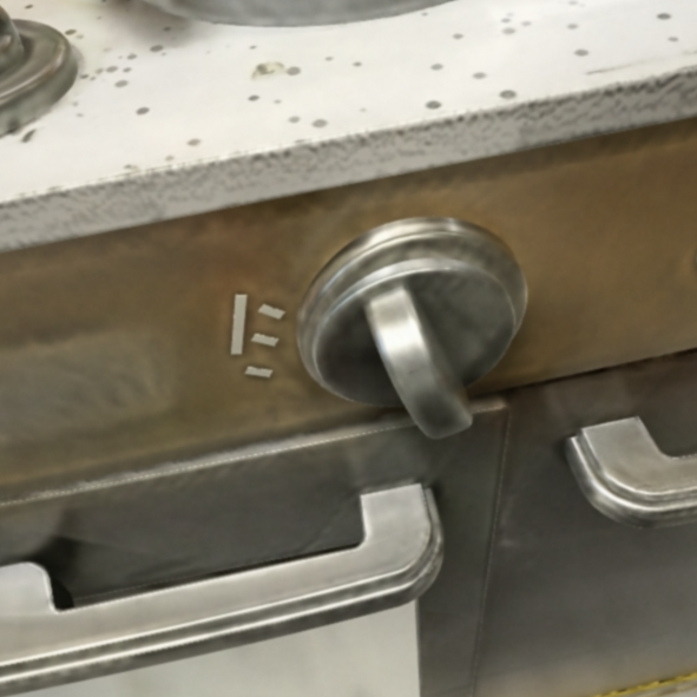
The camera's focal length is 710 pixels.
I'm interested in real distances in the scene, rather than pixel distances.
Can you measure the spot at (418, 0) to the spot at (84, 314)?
It's about 106 mm.
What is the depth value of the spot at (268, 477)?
Approximately 218 mm.
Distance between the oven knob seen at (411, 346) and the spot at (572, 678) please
It comes to 422 mm.
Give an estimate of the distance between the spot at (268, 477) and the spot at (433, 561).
Straight line: 57 mm.
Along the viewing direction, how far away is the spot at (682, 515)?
Its depth is about 225 mm.
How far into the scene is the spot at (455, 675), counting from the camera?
399 mm from the camera.
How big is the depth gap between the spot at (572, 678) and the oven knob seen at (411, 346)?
Just about 330 mm.
